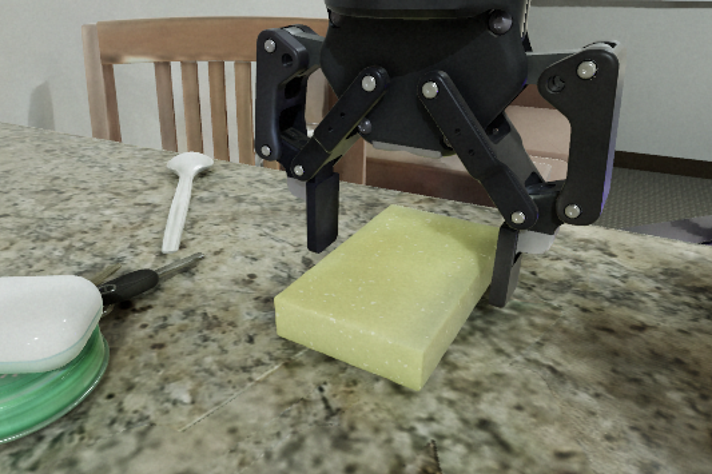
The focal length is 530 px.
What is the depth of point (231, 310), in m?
0.249
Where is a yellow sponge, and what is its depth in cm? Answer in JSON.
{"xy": [400, 335], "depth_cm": 19.7}
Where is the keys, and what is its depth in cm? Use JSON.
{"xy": [127, 285], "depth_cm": 25.5}
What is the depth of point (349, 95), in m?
0.209
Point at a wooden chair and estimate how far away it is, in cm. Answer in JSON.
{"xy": [183, 47], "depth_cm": 86.1}
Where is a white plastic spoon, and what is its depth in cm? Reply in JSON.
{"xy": [197, 162], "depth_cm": 41.0}
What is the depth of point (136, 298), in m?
0.260
